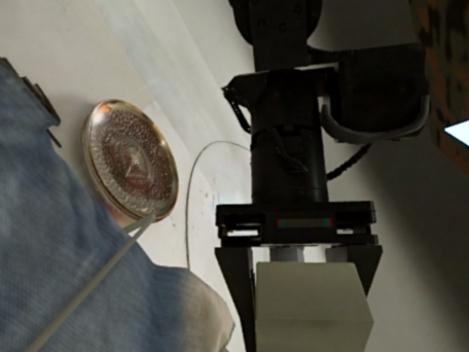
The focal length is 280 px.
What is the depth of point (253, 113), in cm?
19.1
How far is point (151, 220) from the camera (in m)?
0.316
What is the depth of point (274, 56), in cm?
18.3
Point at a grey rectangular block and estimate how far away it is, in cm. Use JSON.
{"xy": [320, 340], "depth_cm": 13.0}
